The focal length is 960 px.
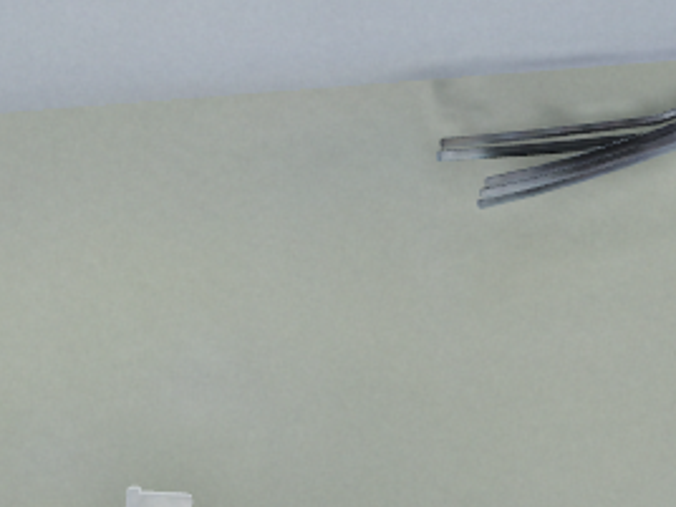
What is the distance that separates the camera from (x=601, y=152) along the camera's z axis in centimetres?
15.4

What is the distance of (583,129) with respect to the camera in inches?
6.10

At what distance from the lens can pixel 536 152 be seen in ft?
0.51

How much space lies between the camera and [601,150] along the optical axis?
0.505 ft
